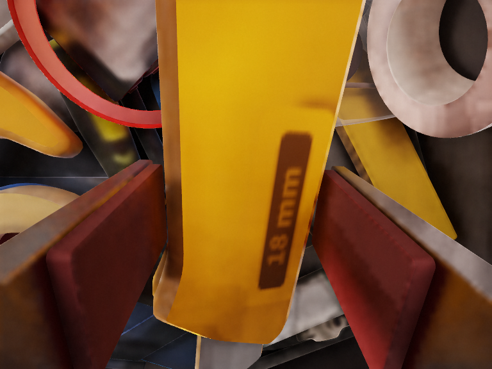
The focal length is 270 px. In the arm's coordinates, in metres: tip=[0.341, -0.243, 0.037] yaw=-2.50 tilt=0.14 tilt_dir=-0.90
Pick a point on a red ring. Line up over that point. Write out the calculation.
Red ring: pixel (41, 56)
Going straight down, the gripper lands at: (240, 167)
Error right in the image ≈ -0.060 m
Error up in the image ≈ 0.040 m
Image right, in the arm's axes = (cos(yaw), sin(yaw)) = (cos(-2.50), sin(-2.50)) = (-0.801, -0.598)
Image up, in the arm's axes = (-sin(yaw), cos(yaw)) = (0.598, -0.801)
Move = error right × image right + error up × image up = -0.060 × (-0.801, -0.598) + 0.040 × (0.598, -0.801) = (0.072, 0.004) m
Goal = tip + move = (0.341, -0.243) + (0.072, 0.004) = (0.413, -0.239) m
Length of the move = √(0.072² + 0.004²) = 0.072 m
Lined up to begin with (within 0.02 m)? 0.072 ≥ 0.02, so no
